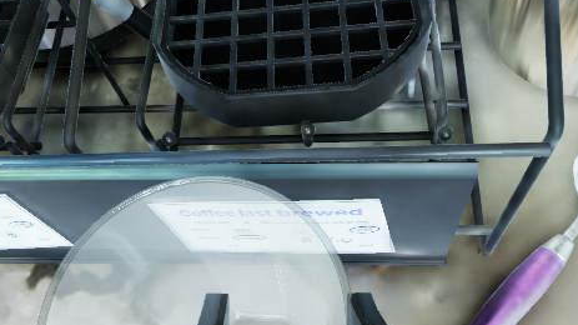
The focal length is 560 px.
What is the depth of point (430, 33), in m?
0.215
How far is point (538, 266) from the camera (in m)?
0.257
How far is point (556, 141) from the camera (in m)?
0.183
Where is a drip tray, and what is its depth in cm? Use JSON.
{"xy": [330, 106], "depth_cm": 20.6}
